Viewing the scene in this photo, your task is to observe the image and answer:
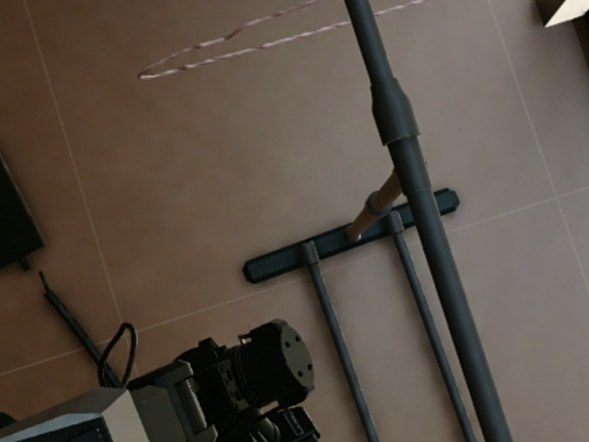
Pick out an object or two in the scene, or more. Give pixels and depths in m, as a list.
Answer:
- charger (10, 238): 2.070 m
- clothes rack (408, 172): 0.970 m

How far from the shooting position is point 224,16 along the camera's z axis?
2115 millimetres

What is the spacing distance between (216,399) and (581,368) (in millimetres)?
1147

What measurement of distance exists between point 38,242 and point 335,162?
1.707 ft

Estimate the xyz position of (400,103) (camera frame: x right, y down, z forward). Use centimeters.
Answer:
(8.3, -9.2, 97.1)

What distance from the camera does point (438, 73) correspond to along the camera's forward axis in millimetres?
2098

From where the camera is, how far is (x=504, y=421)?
3.146ft

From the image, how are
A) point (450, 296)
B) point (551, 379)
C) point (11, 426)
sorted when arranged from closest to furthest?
point (11, 426) → point (450, 296) → point (551, 379)

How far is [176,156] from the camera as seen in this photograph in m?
2.102

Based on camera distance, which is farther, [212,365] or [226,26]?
[226,26]

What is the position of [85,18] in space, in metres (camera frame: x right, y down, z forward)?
(-0.363, -0.352, 2.122)

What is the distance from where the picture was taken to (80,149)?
2108mm

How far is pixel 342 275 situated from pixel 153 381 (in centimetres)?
113.6

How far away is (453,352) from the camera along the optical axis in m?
2.068

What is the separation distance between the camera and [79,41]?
212.0 cm

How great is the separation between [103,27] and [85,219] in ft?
1.098

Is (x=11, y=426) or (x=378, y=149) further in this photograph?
(x=378, y=149)

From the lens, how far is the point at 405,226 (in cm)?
206.9
